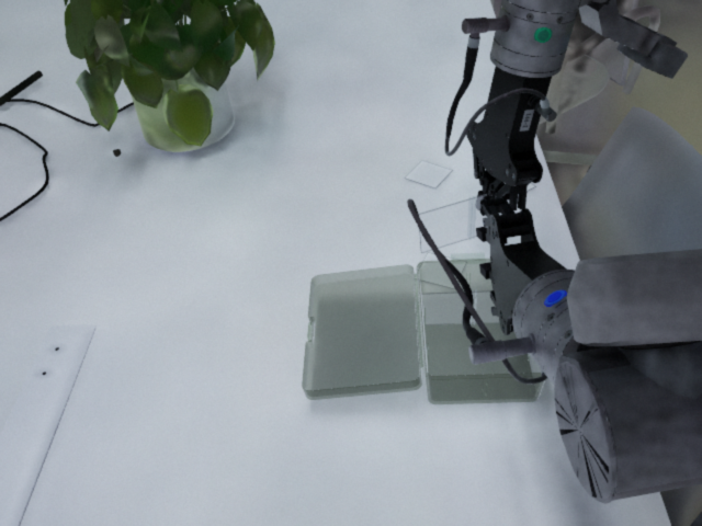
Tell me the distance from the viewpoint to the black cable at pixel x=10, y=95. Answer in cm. 115.5 centimeters.
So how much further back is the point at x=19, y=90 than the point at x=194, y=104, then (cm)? 22.8 centimeters.
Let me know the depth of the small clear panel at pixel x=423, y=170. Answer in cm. 93.5 centimeters.
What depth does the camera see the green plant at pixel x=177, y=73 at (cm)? 89.7 centimeters.
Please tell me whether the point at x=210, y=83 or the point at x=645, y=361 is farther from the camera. The point at x=210, y=83.
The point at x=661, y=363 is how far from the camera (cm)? 26.3 centimeters.
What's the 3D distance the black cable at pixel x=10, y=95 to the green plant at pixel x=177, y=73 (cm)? 43.7 centimeters.
